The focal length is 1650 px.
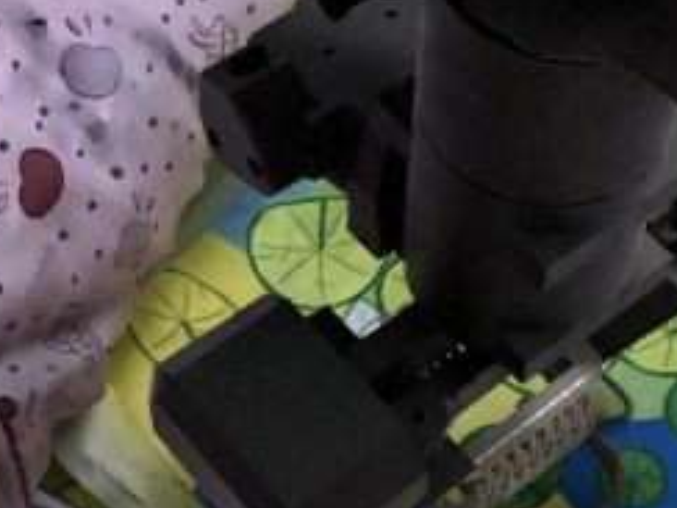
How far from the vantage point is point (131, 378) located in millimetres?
597

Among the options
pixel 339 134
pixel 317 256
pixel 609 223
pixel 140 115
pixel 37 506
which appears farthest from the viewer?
pixel 317 256

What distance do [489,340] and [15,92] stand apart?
0.611 ft

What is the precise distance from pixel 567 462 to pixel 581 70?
0.277 metres

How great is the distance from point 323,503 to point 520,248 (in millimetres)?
72

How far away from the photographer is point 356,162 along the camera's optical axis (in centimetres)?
38.8

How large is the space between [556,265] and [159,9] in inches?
8.67

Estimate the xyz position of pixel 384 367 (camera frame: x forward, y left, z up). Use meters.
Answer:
(0.390, -0.011, -0.027)

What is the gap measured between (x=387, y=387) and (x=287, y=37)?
0.303 ft

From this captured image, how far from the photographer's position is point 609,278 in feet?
1.232

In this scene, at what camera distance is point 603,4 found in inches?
11.61

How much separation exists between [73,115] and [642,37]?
0.842 ft

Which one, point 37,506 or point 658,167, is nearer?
point 658,167

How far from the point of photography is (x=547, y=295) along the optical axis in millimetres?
370

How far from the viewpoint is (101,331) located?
54.1cm

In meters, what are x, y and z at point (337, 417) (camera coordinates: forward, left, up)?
(0.376, 0.000, -0.037)

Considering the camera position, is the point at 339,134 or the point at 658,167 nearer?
the point at 658,167

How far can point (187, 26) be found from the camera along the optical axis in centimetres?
53.3

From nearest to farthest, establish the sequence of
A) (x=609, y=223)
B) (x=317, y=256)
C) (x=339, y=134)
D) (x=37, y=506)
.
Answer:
(x=609, y=223) < (x=339, y=134) < (x=37, y=506) < (x=317, y=256)

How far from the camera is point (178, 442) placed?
1.274ft

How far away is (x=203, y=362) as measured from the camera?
0.383 meters

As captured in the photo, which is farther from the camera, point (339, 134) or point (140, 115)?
point (140, 115)

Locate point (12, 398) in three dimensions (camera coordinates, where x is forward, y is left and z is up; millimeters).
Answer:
(483, 94, -42)
